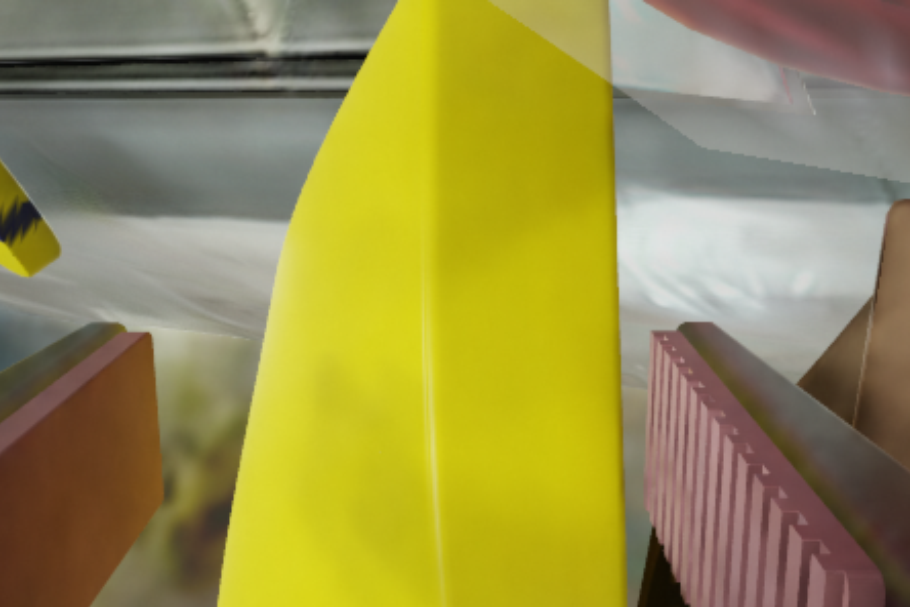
gap fingertips the surface at (369, 329) - 11 mm
depth to the surface at (345, 271) - 131 mm
the surface at (456, 87) forward offset from fingertips along the gripper's pointing direction - 7 mm
the surface at (456, 87) offset from gripper (L/R) - 6 mm right
Wrist camera up/down from the gripper axis toward the surface at (345, 271) - up
